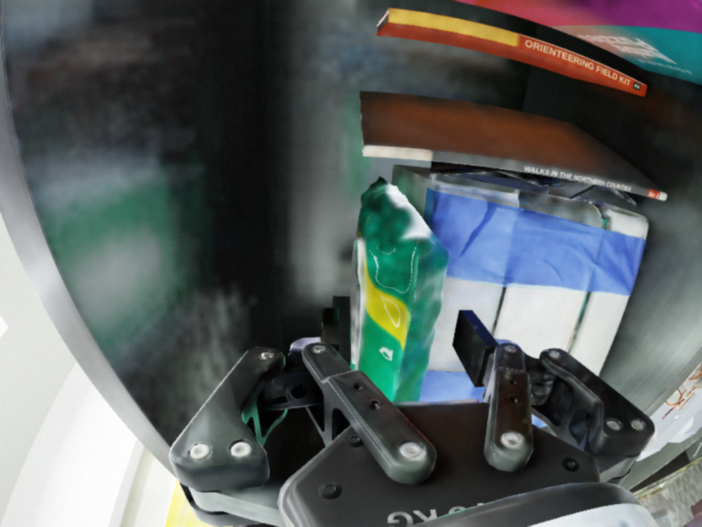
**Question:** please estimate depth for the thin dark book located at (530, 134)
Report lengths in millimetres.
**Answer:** 215 millimetres

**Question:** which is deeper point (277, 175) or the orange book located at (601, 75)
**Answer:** point (277, 175)

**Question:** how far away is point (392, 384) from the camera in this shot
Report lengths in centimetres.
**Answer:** 16.6 centimetres

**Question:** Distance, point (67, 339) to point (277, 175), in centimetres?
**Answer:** 36.9 centimetres

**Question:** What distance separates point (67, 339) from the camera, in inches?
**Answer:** 4.6 inches

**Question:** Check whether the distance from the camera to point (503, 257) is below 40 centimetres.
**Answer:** yes

